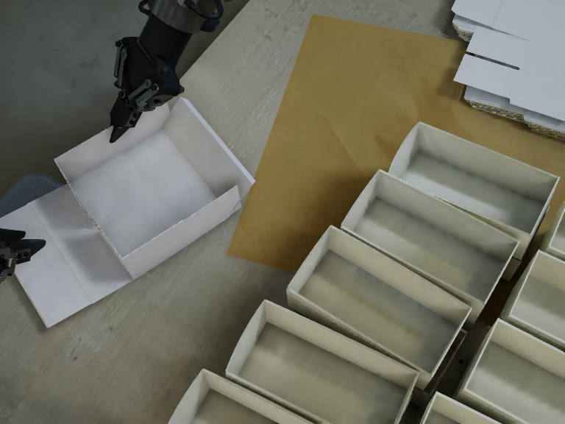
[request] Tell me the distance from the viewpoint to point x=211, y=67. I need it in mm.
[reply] It's about 932mm away.
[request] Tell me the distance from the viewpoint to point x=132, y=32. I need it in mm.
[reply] It's about 2138mm away.
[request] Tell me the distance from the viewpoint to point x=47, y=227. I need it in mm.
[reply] It's about 820mm away.
